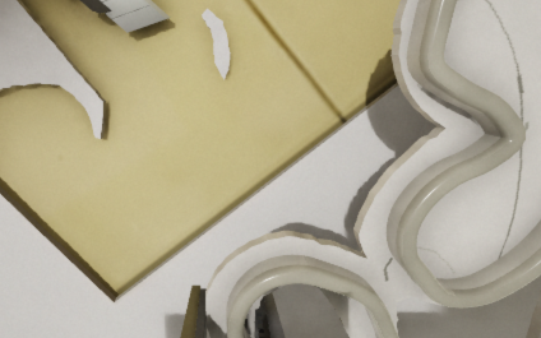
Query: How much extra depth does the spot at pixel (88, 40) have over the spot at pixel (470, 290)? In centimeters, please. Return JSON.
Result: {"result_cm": 2.5}
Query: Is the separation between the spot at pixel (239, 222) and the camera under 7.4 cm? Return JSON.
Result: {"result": false}
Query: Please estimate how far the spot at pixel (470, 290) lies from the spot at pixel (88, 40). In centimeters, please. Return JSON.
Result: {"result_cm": 19.0}
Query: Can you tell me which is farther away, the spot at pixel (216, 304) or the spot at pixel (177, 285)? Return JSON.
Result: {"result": "spot at pixel (177, 285)"}
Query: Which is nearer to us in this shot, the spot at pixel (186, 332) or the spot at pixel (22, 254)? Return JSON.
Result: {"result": "spot at pixel (186, 332)"}
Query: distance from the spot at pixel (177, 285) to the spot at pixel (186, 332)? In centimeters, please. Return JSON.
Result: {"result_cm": 8.1}
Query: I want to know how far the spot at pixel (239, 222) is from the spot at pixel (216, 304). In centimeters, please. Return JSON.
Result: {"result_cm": 6.3}
